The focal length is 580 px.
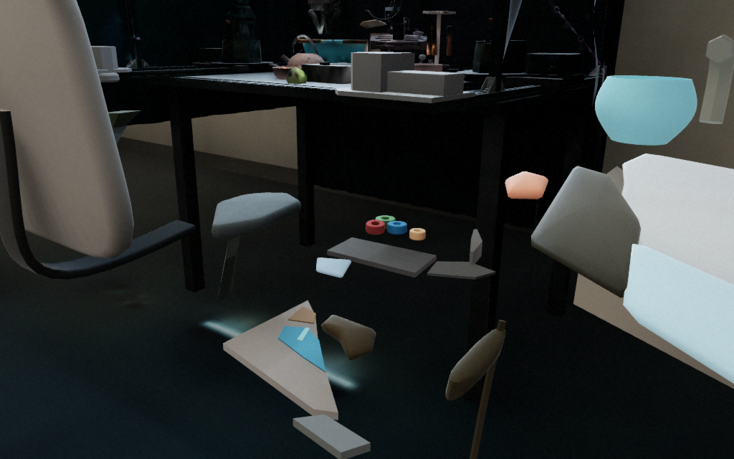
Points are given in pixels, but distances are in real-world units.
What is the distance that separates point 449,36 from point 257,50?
666mm

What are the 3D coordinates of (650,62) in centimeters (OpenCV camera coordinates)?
(112.9, -66.4, 230.9)

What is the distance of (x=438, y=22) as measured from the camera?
167.5 cm

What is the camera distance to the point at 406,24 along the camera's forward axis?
1595 millimetres

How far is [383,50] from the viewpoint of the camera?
5.119 ft

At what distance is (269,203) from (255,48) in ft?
3.50

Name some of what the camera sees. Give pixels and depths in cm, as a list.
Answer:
- long board [373,252]: 93.5 cm
- kettle [304,57]: 177.2 cm

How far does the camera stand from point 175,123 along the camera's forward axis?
6.250 ft

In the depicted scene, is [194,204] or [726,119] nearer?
[194,204]

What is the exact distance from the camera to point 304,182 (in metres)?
2.46

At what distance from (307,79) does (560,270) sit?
101.0 cm

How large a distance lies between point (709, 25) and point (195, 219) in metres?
2.02

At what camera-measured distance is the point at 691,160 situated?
2.31m

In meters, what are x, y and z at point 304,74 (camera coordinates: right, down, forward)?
(-0.162, -0.404, 1.518)

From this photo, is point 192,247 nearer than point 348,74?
No

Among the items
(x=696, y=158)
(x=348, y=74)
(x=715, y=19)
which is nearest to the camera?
(x=348, y=74)

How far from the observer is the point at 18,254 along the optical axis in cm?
101.6

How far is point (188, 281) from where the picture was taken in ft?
6.84
